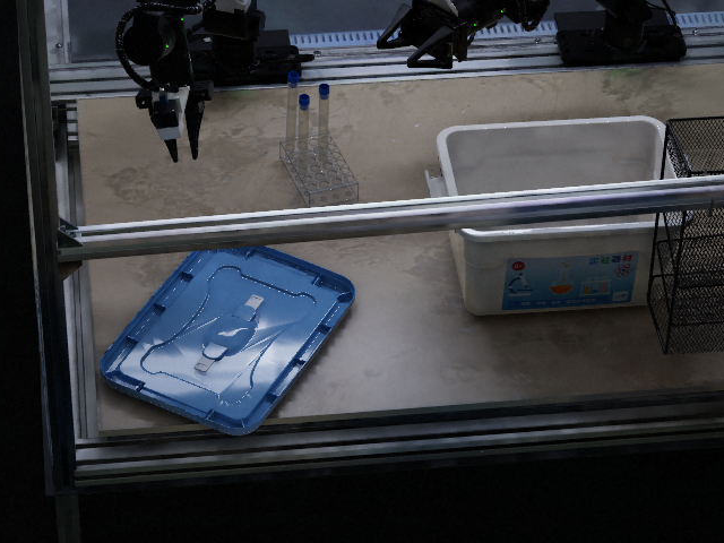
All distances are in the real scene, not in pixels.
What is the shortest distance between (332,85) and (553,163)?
0.451 metres

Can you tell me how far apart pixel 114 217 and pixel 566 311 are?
66.4cm

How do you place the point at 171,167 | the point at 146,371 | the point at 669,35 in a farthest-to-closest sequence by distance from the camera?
the point at 669,35
the point at 171,167
the point at 146,371

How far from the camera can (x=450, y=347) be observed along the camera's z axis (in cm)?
328.3

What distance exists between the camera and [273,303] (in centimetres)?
332.7

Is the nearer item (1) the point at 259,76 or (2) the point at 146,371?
(2) the point at 146,371

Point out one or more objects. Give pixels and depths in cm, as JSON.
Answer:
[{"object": "blue bin lid", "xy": [207, 369], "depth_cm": 322.6}, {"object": "black wire mesh rack", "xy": [710, 284], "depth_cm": 309.7}, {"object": "test tube", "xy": [290, 123], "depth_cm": 350.1}]

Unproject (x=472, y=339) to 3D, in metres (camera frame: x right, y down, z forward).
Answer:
(0.151, 0.094, 3.295)

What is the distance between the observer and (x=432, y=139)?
142.27 inches

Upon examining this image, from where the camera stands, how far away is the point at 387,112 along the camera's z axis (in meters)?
3.659

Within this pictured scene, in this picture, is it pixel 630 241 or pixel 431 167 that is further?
pixel 431 167

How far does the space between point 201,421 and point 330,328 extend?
241 mm

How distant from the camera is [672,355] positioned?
3.284 meters

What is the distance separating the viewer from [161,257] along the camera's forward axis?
11.157 ft

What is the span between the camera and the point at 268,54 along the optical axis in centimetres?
373.1

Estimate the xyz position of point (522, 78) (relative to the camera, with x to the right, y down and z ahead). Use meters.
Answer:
(0.249, -0.300, 3.731)

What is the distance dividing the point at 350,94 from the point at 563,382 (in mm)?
682

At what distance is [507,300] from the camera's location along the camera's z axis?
330.5 cm
